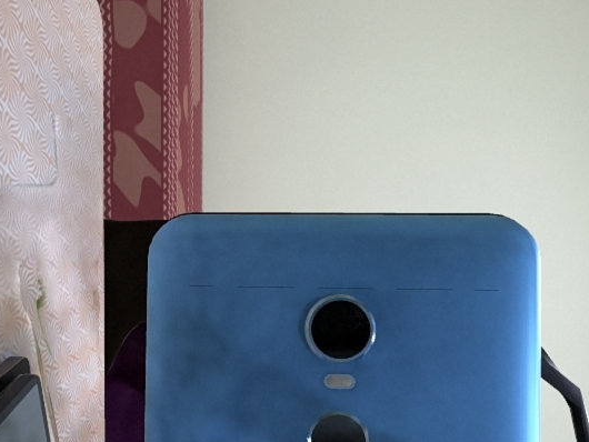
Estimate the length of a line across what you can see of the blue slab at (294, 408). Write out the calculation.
Actual span ≈ 7.2 cm
Endpoints: (143, 407), (539, 410)
Span in pixels = √((539 - 143)² + (410 - 407)²) = 396 px
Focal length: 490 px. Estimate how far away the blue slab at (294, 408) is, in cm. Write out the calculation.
Depth = focal length · actual span / span in pixels = 490 · 7.2 / 396 = 8.9 cm
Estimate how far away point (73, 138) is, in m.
0.356
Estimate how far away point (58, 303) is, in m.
0.332
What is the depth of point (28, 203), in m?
0.292
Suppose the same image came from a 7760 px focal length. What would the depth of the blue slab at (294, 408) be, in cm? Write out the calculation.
Depth = focal length · actual span / span in pixels = 7760 · 7.2 / 396 = 141.1 cm
